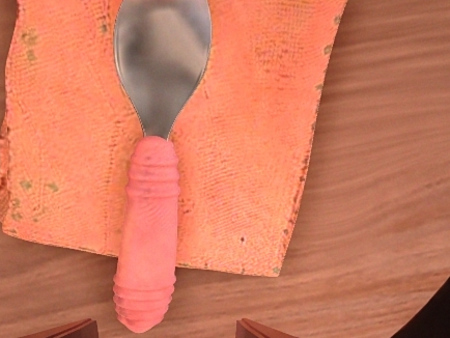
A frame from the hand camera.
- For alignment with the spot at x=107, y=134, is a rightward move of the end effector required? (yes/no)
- no
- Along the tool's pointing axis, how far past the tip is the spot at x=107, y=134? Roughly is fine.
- 7 cm
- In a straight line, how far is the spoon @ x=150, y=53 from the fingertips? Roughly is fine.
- 9 cm
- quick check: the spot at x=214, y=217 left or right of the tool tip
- right
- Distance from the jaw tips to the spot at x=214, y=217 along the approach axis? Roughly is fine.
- 6 cm
